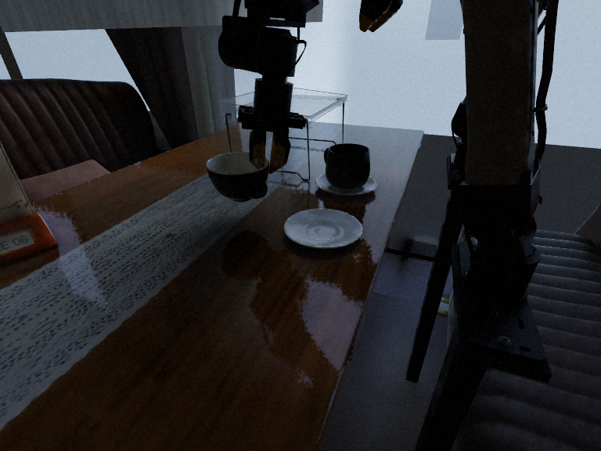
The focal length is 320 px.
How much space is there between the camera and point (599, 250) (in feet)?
3.528

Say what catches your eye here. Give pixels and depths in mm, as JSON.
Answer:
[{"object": "clear acrylic stand", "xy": [325, 103], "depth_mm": 806}, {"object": "cup", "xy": [235, 184], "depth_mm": 497}, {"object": "white saucer", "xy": [322, 225], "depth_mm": 546}, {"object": "black mug", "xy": [347, 169], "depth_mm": 628}]

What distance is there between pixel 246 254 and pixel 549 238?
1.167m

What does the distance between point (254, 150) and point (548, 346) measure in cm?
79.6

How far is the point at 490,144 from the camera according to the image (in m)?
0.308

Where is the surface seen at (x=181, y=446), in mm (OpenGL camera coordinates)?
(-95, -177, -254)

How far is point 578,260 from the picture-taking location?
39.44 inches

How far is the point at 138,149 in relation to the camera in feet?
5.424

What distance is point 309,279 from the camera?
0.431 metres

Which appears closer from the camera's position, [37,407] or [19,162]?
[37,407]

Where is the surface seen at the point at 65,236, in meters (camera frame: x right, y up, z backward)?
(-0.396, -0.018, -0.534)

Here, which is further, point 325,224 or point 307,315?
point 325,224

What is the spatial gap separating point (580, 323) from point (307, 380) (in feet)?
2.770

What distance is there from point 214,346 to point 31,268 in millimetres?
325

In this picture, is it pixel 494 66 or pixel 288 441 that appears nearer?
pixel 288 441

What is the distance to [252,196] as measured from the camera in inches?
19.88

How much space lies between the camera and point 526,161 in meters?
0.296

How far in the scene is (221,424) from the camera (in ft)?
0.879
